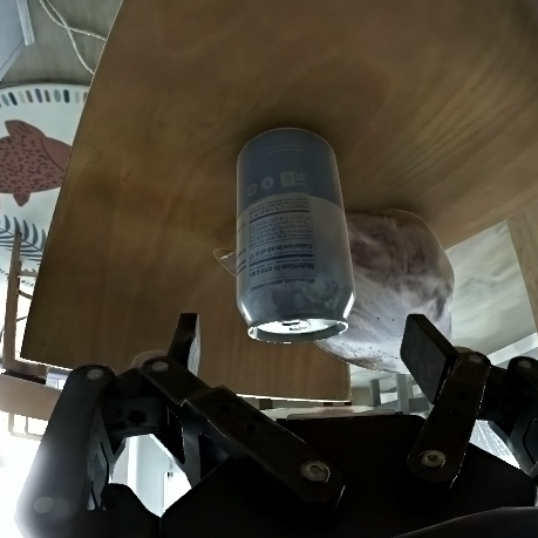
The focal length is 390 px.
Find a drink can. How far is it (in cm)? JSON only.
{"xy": [308, 210], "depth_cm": 20.2}
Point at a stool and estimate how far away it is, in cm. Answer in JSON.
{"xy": [35, 402], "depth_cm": 117.0}
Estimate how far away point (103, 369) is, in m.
0.104
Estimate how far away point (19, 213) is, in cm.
129.8
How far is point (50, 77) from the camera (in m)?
0.810
